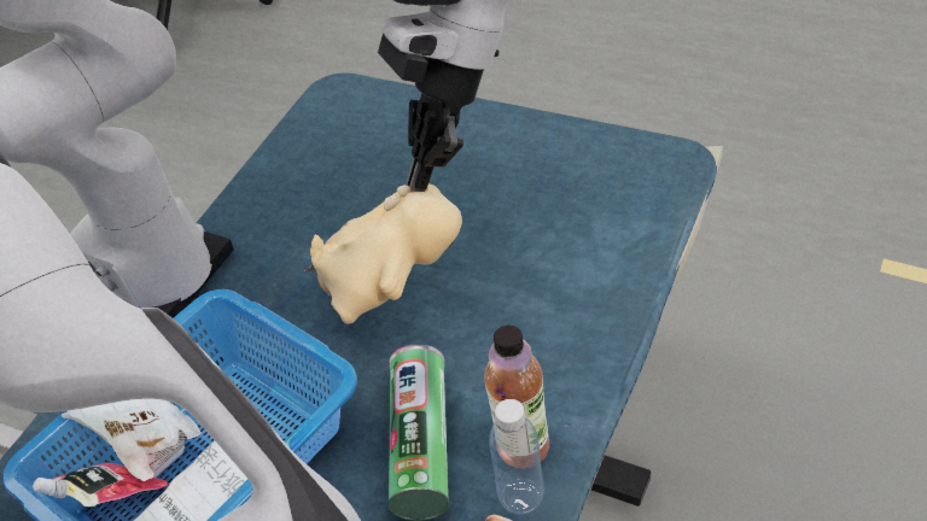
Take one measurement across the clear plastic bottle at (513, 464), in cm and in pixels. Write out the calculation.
Actual size ~ 5.2 cm
Edges: (493, 467), (540, 462)
Size in pixels = sqrt((540 - 493)**2 + (467 - 462)**2) = 47 px
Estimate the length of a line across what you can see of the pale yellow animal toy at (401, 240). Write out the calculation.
Actual size ~ 19.8 cm
Edges: (321, 286), (458, 209)
Size in pixels = sqrt((458 - 321)**2 + (286 - 209)**2) = 157 px
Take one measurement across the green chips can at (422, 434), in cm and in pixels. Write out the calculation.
Actual size ~ 6.5 cm
Edges: (390, 434), (446, 434)
Size in pixels = 446 - 390 = 56 px
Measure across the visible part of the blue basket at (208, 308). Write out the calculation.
Actual size ~ 24.3 cm
Edges: (214, 289), (339, 427)
Size in pixels = sqrt((339 - 214)**2 + (427 - 289)**2) = 186 px
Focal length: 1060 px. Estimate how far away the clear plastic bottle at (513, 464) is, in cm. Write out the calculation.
Distance from the camera = focal length * actual size / size in pixels = 1060 * 5.2 / 47 = 117.3 cm
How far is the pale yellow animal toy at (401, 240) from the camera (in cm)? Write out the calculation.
Distance from the camera = focal length * actual size / size in pixels = 1060 * 19.8 / 157 = 133.7 cm
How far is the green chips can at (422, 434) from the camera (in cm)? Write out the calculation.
Distance from the camera = focal length * actual size / size in pixels = 1060 * 6.5 / 56 = 123.0 cm
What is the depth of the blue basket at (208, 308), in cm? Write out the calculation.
Distance from the camera = focal length * actual size / size in pixels = 1060 * 24.3 / 186 = 138.5 cm
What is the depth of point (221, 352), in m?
1.38
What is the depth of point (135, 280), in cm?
142.3
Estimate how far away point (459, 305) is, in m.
1.43
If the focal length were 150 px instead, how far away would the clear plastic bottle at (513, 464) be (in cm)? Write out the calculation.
Distance from the camera = focal length * actual size / size in pixels = 150 * 5.2 / 47 = 16.6 cm
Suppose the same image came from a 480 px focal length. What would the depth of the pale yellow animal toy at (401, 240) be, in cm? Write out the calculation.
Distance from the camera = focal length * actual size / size in pixels = 480 * 19.8 / 157 = 60.5 cm
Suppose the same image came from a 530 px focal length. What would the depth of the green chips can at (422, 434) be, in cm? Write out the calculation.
Distance from the camera = focal length * actual size / size in pixels = 530 * 6.5 / 56 = 61.5 cm
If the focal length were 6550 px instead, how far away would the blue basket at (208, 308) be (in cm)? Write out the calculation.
Distance from the camera = focal length * actual size / size in pixels = 6550 * 24.3 / 186 = 855.7 cm
